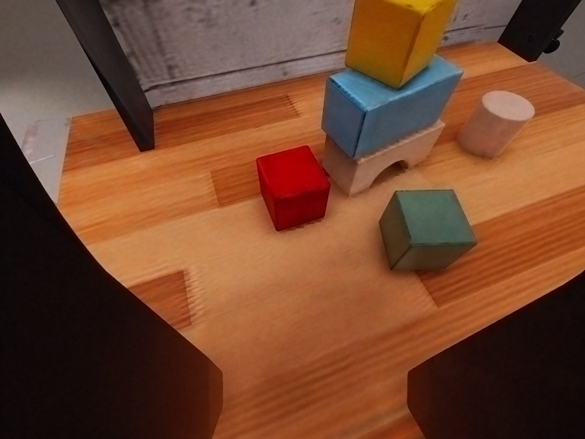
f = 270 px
<question>Need the closer of the red block at pixel column 302, row 193 and point column 556, row 409 to the camera.</question>
<answer>That's point column 556, row 409.</answer>
<question>What's the distance from my viewpoint to the cylinder at pixel column 501, row 119? Report lengths in centimeters.</question>
<answer>It's roughly 15 centimeters from the lens.</answer>
<question>From this vantage point, how far off is the blue block at pixel column 375, row 118? Report lengths in centimeters.</question>
<answer>Roughly 12 centimeters from the viewpoint.</answer>
